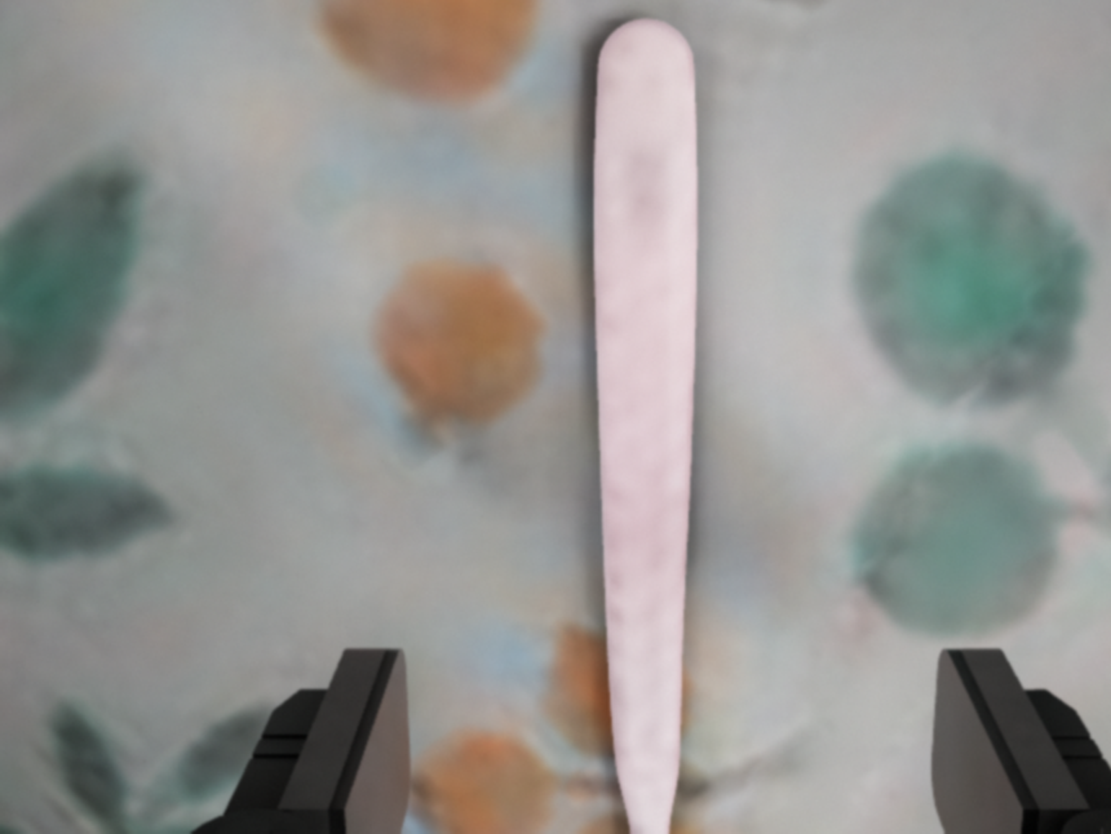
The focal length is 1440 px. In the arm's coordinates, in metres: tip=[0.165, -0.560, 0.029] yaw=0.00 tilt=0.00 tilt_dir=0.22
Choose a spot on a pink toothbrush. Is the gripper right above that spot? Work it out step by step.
Pink toothbrush: at (633, 483)
Going straight down, the gripper lands at: (664, 616)
Offset right in the image ~ -0.005 m
Offset up in the image ~ 0.020 m
Image right, in the arm's axes = (cos(yaw), sin(yaw)) = (cos(0.00), sin(0.00)) = (1.000, 0.000)
Image up, in the arm's axes = (-sin(yaw), cos(yaw)) = (0.000, 1.000)
Move = offset right * image right + offset up * image up = -0.005 * (1.000, 0.000) + 0.020 * (0.000, 1.000) = (-0.005, 0.020) m
Goal = tip + move = (0.165, -0.560) + (-0.005, 0.020) = (0.160, -0.540) m
Distance to move = sqrt((-0.005)**2 + 0.020**2) = 0.021 m
Lined up (within 0.02 m)? 0.021 >= 0.02, so no
